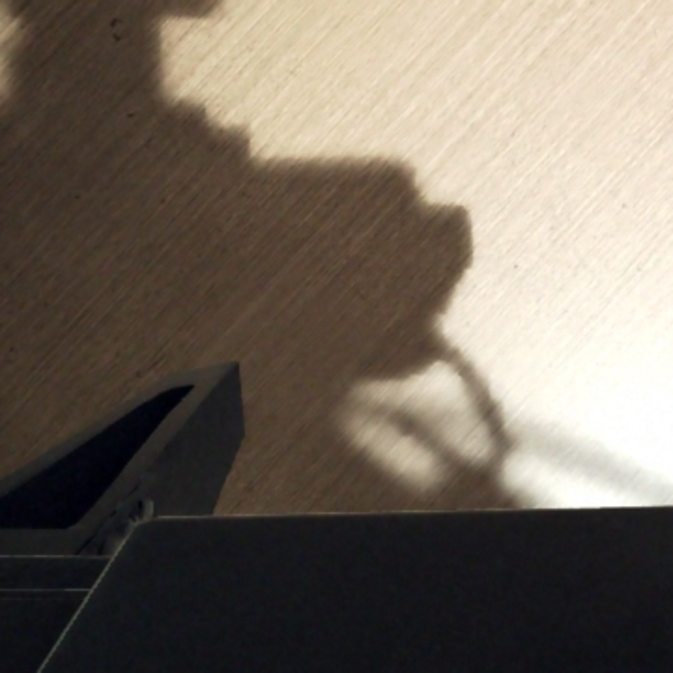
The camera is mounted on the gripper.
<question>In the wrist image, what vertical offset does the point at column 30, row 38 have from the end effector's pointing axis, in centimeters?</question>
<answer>up by 3 cm</answer>
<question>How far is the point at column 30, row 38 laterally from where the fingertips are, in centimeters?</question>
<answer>left by 13 cm</answer>
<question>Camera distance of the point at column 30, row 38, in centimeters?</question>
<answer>28 cm</answer>
